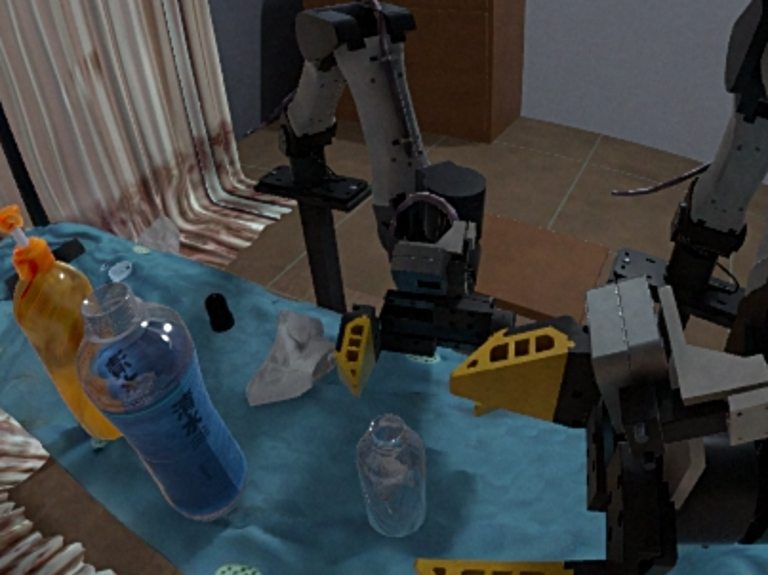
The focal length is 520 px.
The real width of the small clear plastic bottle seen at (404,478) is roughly 4.8 cm.
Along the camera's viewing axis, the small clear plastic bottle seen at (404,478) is 36.1 cm out.
